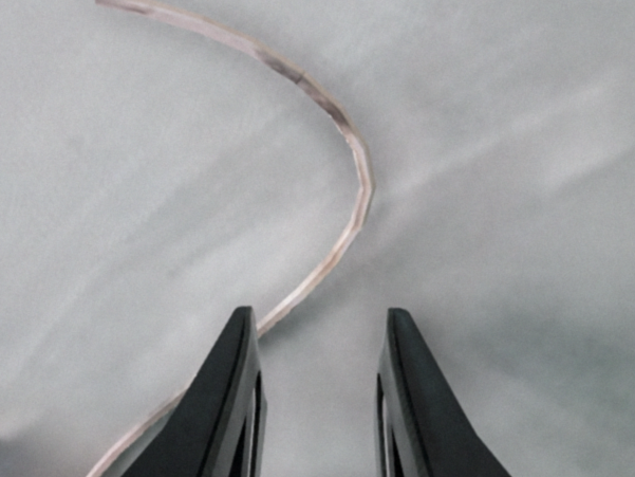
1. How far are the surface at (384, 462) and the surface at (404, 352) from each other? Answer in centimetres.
2.2
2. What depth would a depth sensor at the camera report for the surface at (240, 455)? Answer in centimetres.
10.2
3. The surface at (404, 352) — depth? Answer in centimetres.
9.5
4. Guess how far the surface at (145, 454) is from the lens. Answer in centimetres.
7.4
